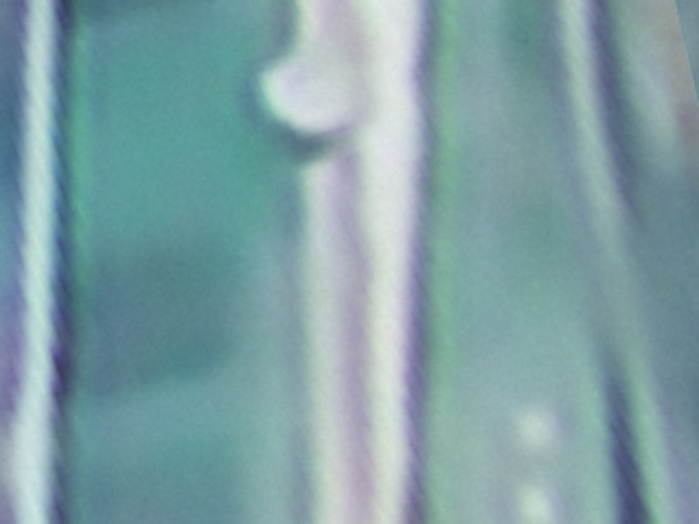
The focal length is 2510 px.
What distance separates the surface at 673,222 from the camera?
0.117m
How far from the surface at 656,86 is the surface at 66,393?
0.033m
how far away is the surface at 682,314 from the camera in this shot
0.113m
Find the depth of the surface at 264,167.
0.120m
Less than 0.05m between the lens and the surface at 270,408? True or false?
False
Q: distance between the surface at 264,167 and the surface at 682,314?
0.021m
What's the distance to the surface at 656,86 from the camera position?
0.122m
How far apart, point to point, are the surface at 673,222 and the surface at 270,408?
0.021m
